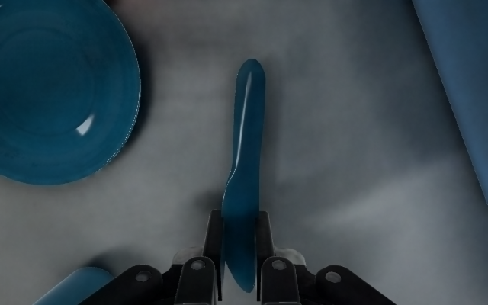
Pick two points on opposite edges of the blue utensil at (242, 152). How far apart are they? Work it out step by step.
Actual span ≈ 10.1 cm
Edge pixels: (236, 282), (248, 59)
Apparent span = √((248 - 236)² + (282 - 59)²) = 223 px
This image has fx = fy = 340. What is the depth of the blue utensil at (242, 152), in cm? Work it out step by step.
Depth = focal length × actual span / apparent span = 340 × 10.1 / 223 = 15.4 cm
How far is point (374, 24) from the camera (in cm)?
15.8
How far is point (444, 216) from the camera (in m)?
0.175
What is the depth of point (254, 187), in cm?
15.0
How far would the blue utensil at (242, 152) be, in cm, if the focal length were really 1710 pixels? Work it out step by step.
Depth = focal length × actual span / apparent span = 1710 × 10.1 / 223 = 77.4 cm
